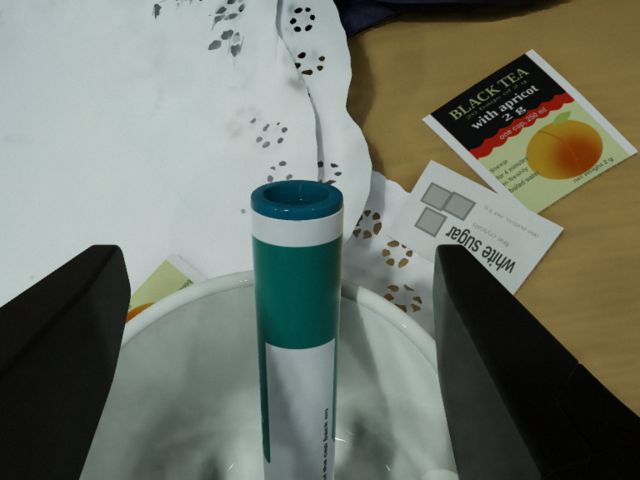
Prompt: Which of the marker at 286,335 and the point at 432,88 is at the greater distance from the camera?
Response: point at 432,88

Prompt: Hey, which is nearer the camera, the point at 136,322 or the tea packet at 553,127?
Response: point at 136,322

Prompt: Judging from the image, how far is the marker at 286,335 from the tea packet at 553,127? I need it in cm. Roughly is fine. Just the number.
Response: 18

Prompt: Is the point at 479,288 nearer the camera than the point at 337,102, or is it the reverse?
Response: point at 479,288

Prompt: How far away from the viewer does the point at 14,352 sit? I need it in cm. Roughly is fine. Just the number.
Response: 9

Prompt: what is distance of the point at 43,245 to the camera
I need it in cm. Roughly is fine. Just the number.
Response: 28

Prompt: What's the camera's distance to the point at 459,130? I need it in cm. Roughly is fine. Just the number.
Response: 29

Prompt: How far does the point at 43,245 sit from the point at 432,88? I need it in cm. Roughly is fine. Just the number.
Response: 17

